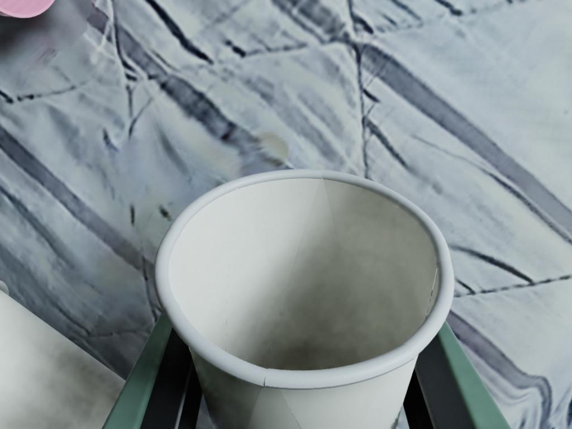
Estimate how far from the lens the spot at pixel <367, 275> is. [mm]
149 mm
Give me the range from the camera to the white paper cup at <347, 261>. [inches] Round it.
6 in
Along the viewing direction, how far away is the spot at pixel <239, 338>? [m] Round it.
0.16 m
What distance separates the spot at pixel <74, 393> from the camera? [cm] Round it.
18 cm
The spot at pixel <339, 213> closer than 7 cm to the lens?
no
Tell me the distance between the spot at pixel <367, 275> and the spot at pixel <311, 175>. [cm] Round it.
3 cm
